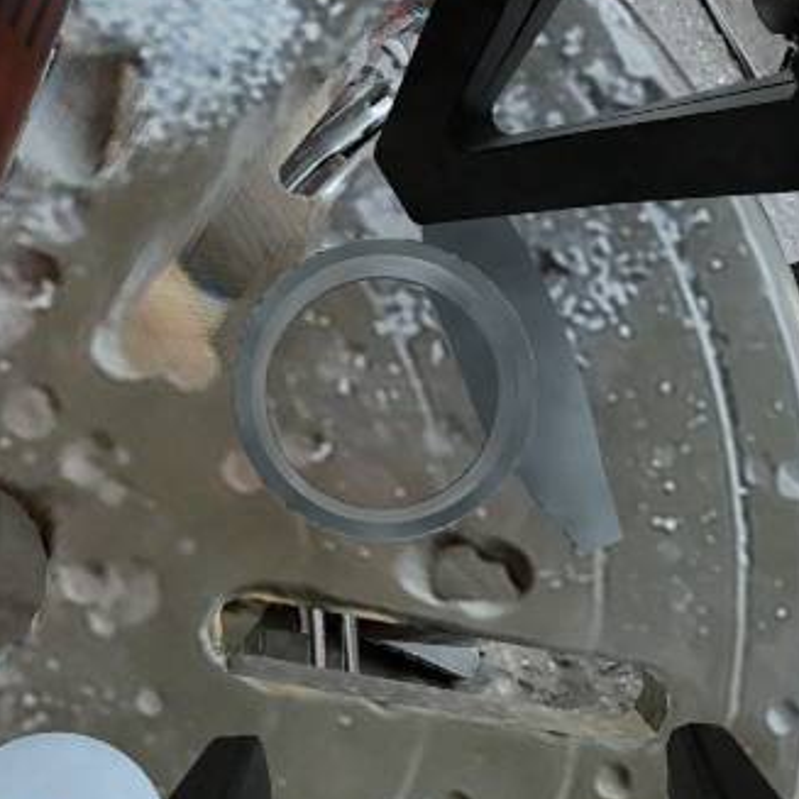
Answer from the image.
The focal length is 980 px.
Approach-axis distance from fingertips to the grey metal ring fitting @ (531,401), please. approx. 0.044 m
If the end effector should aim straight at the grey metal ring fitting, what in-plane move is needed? 0.009 m right; 0.016 m up
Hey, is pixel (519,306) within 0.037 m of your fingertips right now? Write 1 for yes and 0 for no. 0
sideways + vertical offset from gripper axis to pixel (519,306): 0.009 m right; 0.019 m up
